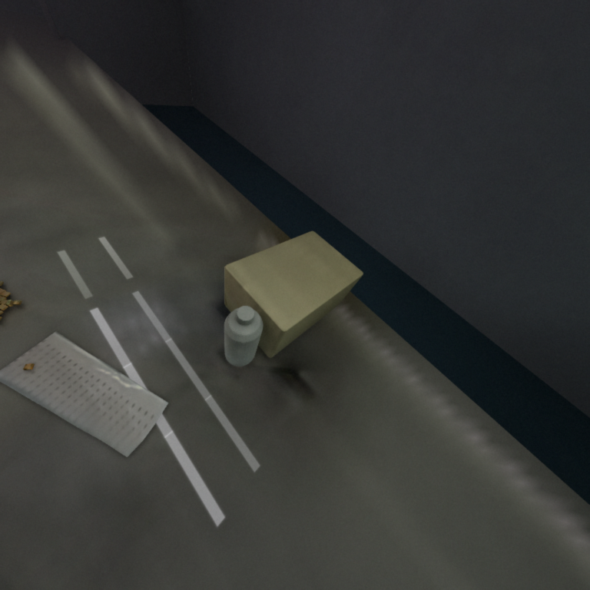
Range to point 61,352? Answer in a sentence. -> From the lens, point 61,352 is about 42.9 cm away.
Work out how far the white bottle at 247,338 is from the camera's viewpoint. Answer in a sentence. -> From where the picture was taken, the white bottle at 247,338 is about 38.2 cm away.
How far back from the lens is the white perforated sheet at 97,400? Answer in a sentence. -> The depth of the white perforated sheet at 97,400 is 40.0 cm.
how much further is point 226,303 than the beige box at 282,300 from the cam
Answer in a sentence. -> The additional distance from the camera to point 226,303, beyond the beige box at 282,300, is 12.3 cm.
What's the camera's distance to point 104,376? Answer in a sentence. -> From where the picture was taken, point 104,376 is about 42.4 cm away.
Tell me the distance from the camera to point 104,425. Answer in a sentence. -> The photo places point 104,425 at a depth of 38.3 cm.
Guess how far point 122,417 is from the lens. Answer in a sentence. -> The z-distance from the camera to point 122,417 is 39.5 cm.
